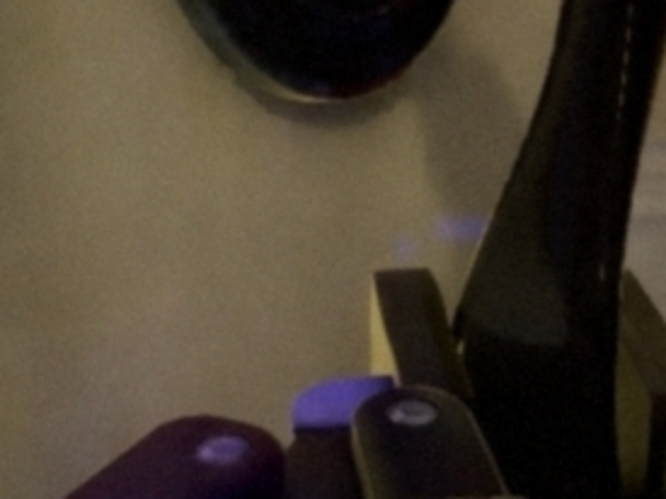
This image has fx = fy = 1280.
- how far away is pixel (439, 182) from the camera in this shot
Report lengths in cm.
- 21.4 cm
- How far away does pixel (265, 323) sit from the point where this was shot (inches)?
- 7.3 in
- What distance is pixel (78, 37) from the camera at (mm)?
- 157 mm
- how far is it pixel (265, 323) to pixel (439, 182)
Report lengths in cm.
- 4.5 cm
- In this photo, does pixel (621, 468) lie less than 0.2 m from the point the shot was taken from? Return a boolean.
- True
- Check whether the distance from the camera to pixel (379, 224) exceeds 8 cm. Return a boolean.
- True
